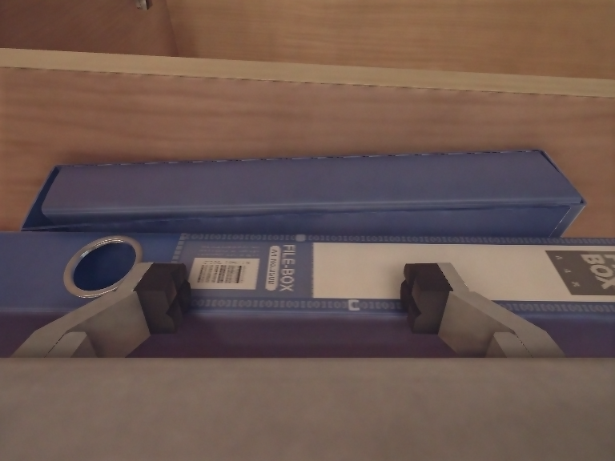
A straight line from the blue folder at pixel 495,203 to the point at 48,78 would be 7.3 inches long.
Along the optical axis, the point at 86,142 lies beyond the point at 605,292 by 1.3 inches.
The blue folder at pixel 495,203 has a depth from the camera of 5.1 inches.
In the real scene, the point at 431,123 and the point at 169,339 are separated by 5.7 inches, point to point.
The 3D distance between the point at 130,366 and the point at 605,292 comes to 6.1 inches.
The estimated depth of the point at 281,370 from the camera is 2.5 inches.
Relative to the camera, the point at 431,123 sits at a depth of 5.8 inches.
